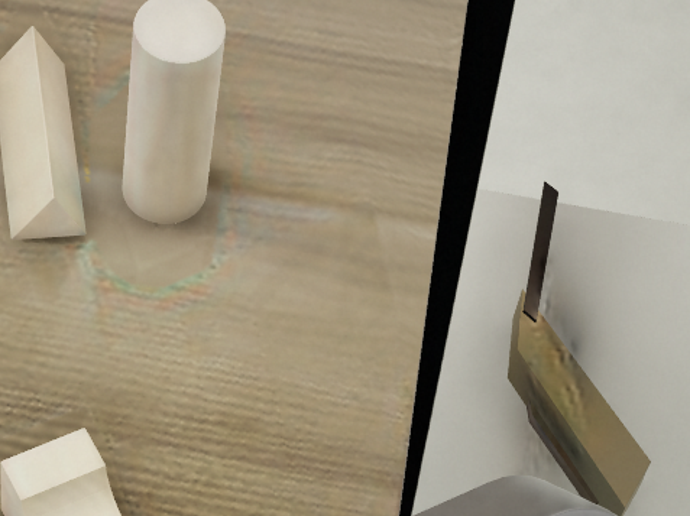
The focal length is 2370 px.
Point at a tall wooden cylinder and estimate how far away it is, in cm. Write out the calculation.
Pixel: (169, 39)
Opposite edges: (127, 104), (215, 111)
Span in the image = sqrt((215 - 127)**2 + (111 - 104)**2) = 88 px
Real span ~ 2.9 cm
Distance from the camera = focal length * real span / span in the image = 2370 * 2.9 / 88 = 78.1 cm
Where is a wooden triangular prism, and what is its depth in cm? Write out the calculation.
Pixel: (16, 80)
Opposite edges: (0, 137), (72, 129)
Span in the image = sqrt((72 - 0)**2 + (137 - 129)**2) = 72 px
Real span ~ 2.5 cm
Distance from the camera = focal length * real span / span in the image = 2370 * 2.5 / 72 = 82.3 cm
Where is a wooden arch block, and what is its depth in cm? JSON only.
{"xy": [57, 489], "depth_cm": 72.3}
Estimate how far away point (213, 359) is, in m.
0.79
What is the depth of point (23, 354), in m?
0.78
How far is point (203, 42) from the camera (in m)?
0.75
